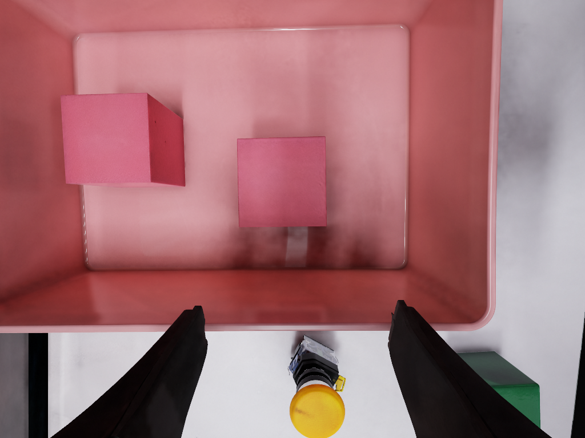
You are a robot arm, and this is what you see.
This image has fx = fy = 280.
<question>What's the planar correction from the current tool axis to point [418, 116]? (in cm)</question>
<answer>right: 10.0 cm; up: 6.6 cm</answer>
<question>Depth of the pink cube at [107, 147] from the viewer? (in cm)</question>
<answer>18.7 cm</answer>
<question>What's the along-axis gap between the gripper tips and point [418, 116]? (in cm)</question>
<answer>15.0 cm</answer>
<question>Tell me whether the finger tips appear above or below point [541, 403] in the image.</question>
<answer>above</answer>
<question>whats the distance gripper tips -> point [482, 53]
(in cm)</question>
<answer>17.3 cm</answer>
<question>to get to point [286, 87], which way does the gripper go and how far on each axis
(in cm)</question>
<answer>left: 0.6 cm; up: 8.6 cm; forward: 18.1 cm</answer>
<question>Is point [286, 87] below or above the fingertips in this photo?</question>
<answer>above</answer>
